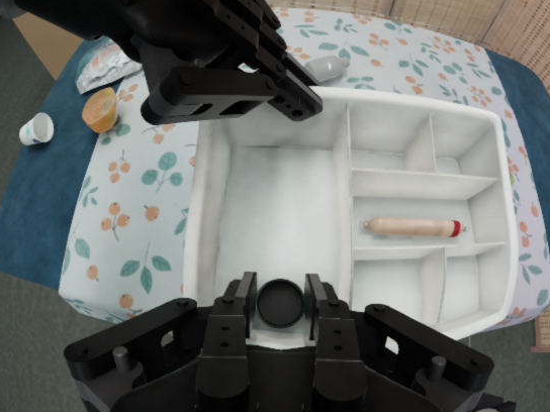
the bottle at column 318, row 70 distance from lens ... 45.6 cm
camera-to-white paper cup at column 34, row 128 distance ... 45.6 cm
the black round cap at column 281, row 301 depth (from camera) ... 15.9 cm
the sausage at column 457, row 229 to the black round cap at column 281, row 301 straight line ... 13.5 cm
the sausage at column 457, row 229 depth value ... 17.3 cm
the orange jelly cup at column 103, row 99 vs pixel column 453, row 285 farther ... the orange jelly cup at column 103, row 99
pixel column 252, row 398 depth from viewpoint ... 5.6 cm
